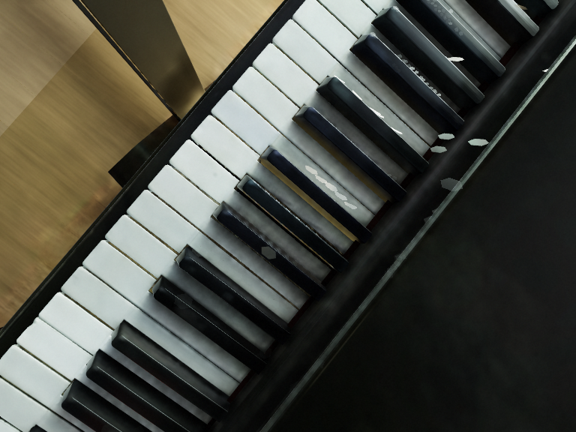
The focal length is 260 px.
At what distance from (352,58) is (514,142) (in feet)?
0.416

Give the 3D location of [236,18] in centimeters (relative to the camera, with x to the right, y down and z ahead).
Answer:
(-18.3, -70.4, 94.3)

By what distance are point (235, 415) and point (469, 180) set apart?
207mm

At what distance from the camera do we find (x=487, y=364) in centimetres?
10.2

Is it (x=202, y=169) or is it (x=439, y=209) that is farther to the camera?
(x=202, y=169)

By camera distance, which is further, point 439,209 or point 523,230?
point 439,209

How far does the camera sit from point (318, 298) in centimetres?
19.6

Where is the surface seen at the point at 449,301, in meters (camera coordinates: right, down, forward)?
(0.071, 0.038, 0.117)

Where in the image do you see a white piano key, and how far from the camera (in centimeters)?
(198, 163), 19.5 centimeters

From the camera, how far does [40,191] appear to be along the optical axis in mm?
904

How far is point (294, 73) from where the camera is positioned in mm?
200

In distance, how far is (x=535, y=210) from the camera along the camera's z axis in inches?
4.56

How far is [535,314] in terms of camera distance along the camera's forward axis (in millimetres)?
101

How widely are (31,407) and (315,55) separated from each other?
32.8 centimetres

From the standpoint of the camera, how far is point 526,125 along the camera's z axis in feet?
0.438

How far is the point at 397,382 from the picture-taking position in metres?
0.113

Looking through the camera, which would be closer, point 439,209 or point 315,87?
point 439,209

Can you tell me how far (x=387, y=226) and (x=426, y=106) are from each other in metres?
0.098
